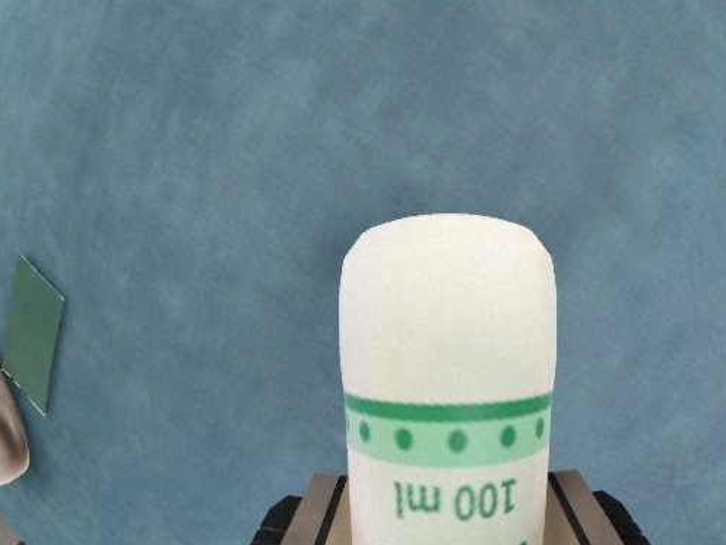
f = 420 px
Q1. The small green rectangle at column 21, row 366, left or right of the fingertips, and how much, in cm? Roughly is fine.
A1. 23cm left.

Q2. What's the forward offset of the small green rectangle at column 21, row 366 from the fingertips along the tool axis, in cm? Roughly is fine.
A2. 8cm.

